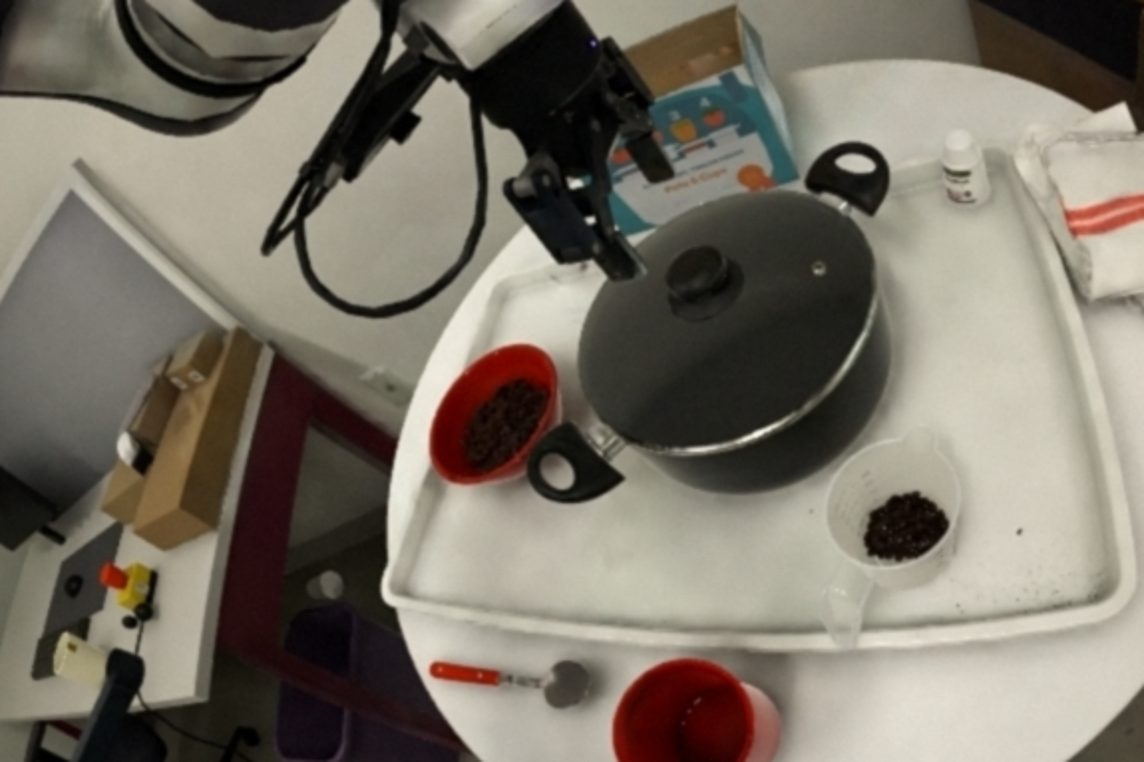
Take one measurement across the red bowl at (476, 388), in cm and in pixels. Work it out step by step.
True size ≈ 16.1 cm
Endpoints: (451, 483), (542, 350)
Apparent size = sqrt((542 - 451)^2 + (483 - 350)^2) = 161 px
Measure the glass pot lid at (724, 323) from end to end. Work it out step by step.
True size ≈ 23.9 cm
Endpoints: (583, 395), (872, 250)
Apparent size = sqrt((872 - 583)^2 + (395 - 250)^2) = 323 px
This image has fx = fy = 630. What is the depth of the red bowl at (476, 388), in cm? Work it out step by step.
Depth = focal length * true size / apparent size = 630 * 16.1 / 161 = 63.0 cm
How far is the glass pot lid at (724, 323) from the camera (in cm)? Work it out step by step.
Depth = focal length * true size / apparent size = 630 * 23.9 / 323 = 46.6 cm
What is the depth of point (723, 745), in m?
0.346
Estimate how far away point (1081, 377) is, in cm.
34.6
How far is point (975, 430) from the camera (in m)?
0.394
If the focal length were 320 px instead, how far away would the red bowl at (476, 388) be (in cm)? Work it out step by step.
Depth = focal length * true size / apparent size = 320 * 16.1 / 161 = 32.0 cm
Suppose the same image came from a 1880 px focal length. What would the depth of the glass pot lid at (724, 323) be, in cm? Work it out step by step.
Depth = focal length * true size / apparent size = 1880 * 23.9 / 323 = 139.1 cm
